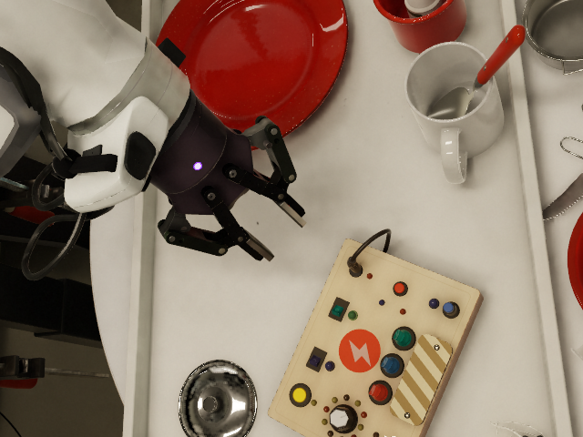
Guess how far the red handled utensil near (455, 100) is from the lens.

73.1 centimeters

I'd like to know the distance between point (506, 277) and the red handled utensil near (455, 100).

18.4 centimeters

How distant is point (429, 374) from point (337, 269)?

13.8 centimeters

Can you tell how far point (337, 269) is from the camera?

72.4 centimeters

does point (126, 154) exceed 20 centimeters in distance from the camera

yep

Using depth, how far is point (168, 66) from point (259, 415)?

39.2 centimeters

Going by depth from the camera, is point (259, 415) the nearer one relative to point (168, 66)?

nope

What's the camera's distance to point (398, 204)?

75.0 centimeters

